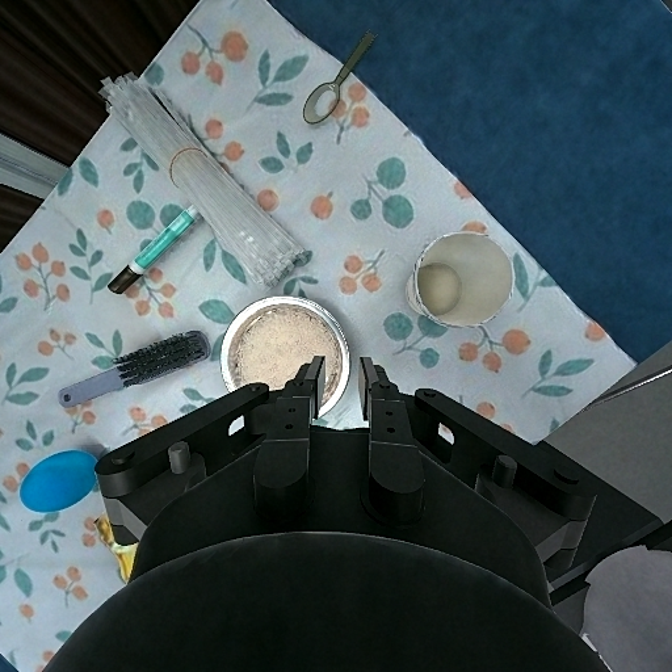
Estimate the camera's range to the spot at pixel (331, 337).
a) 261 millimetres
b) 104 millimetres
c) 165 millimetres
a

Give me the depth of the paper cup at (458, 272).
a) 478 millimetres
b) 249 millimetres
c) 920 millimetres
b

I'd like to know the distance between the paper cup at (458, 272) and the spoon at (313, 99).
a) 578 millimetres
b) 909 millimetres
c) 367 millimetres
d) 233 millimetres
d

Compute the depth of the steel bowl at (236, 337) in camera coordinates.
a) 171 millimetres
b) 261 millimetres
b

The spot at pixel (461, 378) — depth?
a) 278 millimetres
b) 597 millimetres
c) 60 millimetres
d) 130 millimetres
a

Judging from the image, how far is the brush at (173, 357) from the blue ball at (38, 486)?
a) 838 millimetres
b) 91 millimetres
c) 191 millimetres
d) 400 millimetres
c

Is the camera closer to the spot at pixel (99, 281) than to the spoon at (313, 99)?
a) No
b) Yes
a

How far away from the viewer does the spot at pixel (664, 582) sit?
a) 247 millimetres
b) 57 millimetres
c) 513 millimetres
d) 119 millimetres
a

